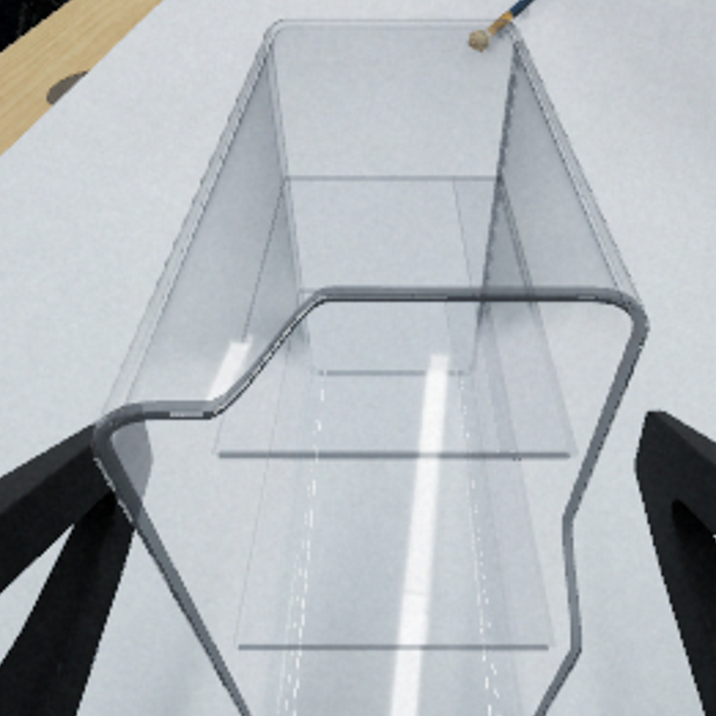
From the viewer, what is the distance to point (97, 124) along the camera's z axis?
320mm

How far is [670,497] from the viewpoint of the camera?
105 mm

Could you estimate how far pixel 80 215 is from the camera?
0.28 metres

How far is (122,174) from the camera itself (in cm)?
29.3

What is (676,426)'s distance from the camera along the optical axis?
10.3 centimetres

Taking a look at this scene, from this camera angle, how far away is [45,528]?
0.298 ft

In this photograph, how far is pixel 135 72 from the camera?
1.161 ft

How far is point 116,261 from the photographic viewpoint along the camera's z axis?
0.844 feet
